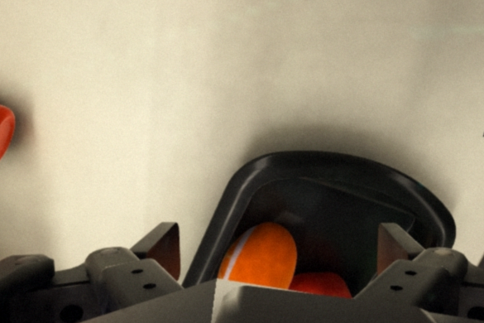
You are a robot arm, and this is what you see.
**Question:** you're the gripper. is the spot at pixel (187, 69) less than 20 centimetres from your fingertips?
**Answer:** yes

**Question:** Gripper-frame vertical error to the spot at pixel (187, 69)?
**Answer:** up 7.5 centimetres

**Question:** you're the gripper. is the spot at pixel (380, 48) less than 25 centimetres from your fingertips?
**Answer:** yes

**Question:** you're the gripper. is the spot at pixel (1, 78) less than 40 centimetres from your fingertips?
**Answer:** yes

